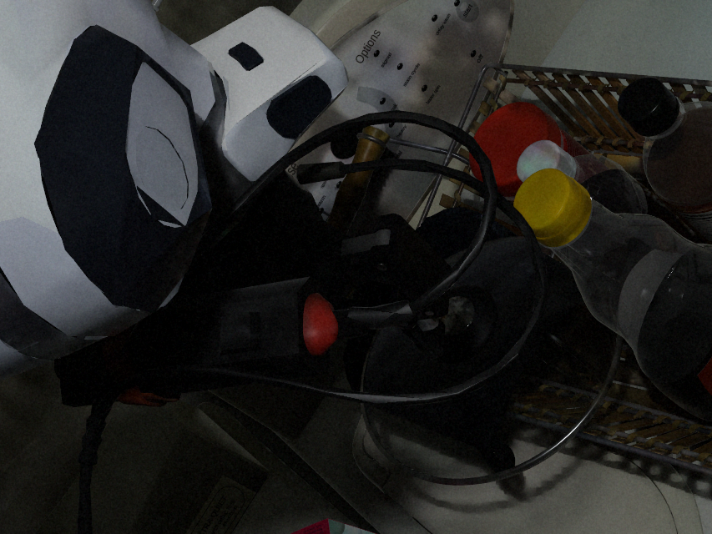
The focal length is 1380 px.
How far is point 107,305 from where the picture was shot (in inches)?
18.77

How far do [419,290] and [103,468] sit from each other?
0.578 m

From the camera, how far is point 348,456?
108.5cm

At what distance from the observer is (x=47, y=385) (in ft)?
4.640

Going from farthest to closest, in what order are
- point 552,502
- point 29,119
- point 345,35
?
point 345,35 > point 552,502 > point 29,119

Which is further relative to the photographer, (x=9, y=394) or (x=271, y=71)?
(x=9, y=394)

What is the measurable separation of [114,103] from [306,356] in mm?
136

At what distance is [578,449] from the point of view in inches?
36.95

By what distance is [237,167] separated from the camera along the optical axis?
590 mm

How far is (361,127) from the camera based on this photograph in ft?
1.912

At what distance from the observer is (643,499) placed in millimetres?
889

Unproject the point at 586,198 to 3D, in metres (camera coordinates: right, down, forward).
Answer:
(0.121, -0.036, 0.723)

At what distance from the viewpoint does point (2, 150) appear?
0.463m

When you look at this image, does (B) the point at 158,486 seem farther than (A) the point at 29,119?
Yes

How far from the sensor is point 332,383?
1126 millimetres

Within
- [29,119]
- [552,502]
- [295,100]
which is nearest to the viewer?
[29,119]

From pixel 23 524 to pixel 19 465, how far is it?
0.237 feet

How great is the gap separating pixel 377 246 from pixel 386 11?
1.535 ft

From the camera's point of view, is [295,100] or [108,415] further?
[108,415]

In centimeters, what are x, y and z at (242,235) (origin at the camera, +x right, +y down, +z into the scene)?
(-5.1, -1.4, 61.8)

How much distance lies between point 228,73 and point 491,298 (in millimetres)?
313

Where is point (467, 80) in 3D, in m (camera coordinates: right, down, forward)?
(0.090, -0.150, 1.105)

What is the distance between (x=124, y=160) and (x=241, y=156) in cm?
12.5
